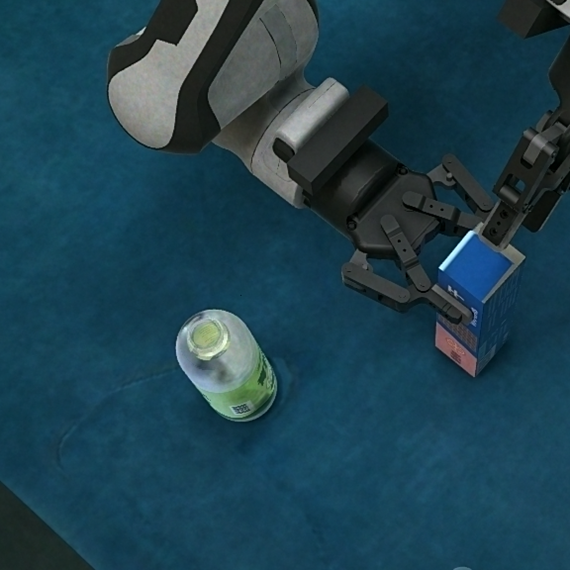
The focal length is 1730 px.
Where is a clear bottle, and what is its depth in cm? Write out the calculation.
Pixel: (222, 361)
Opposite edges: (196, 386), (258, 344)
Size in the image = √((258 - 196)² + (386 - 344)²) = 75 px
True size ≈ 6.1 cm
Depth = focal length · true size / size in the image = 1730 · 6.1 / 75 = 140.7 cm
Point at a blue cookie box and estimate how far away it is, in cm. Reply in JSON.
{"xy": [487, 333], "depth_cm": 141.2}
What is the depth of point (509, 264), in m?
1.311
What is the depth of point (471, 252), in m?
1.317
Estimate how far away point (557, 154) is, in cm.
120.2
